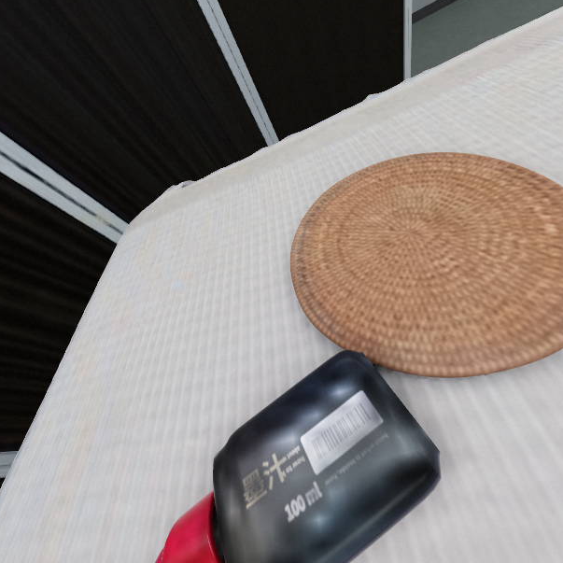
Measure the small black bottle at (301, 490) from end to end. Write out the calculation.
Actual span ≈ 7.4 cm
Edge pixels: (219, 555), (406, 408)
Apparent span = √((406 − 219)² + (555 − 408)²) = 238 px
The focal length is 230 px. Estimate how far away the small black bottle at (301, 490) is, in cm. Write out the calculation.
Depth = focal length × actual span ÷ apparent span = 230 × 7.4 ÷ 238 = 7.2 cm
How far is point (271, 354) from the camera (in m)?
0.134
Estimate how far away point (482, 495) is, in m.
0.079
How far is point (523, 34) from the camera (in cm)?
22.5
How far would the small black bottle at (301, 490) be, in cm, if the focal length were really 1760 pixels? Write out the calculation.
Depth = focal length × actual span ÷ apparent span = 1760 × 7.4 ÷ 238 = 54.7 cm
